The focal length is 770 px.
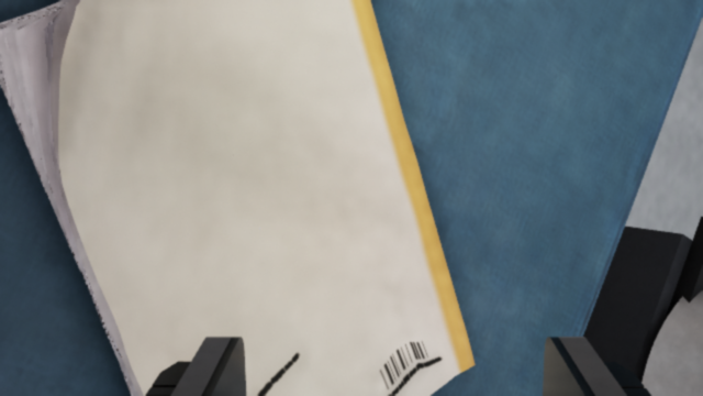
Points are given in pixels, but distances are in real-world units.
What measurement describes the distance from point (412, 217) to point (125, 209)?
0.129m

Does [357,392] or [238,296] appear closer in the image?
[238,296]

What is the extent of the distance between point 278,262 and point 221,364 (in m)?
0.171

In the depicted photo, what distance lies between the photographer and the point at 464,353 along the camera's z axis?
1.188 feet

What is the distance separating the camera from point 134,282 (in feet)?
0.876

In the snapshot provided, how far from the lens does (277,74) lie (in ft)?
0.991

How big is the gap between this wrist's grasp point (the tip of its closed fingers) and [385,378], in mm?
190

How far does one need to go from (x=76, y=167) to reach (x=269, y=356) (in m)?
0.109

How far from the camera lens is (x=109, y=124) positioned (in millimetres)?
257

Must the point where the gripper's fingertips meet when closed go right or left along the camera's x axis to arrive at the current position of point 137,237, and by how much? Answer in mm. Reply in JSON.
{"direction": "left", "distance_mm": 82}

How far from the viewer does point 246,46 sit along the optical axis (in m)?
0.294

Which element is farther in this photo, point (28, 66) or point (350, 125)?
point (350, 125)

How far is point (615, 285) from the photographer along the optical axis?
0.464 meters

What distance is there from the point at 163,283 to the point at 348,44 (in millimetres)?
122

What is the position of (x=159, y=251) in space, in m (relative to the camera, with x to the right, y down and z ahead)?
(-0.068, 0.019, 0.274)

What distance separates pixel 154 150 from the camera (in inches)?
10.68

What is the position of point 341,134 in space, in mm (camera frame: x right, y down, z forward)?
(-4, -26, 320)

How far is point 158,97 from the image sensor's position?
0.892 ft

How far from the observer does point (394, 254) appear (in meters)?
0.337

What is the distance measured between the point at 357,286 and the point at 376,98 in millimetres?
80

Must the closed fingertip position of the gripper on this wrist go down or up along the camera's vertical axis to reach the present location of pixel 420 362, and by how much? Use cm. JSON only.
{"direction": "down", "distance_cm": 3.7}

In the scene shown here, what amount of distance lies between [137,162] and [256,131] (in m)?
0.050

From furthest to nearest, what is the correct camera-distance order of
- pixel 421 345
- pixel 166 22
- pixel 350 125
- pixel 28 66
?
1. pixel 421 345
2. pixel 350 125
3. pixel 166 22
4. pixel 28 66

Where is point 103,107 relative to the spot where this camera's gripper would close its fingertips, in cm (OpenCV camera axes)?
(-9.0, -6.7, 10.2)

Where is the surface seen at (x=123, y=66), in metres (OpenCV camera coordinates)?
(-0.076, -0.044, 0.260)

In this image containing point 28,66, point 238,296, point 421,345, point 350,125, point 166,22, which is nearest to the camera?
point 28,66
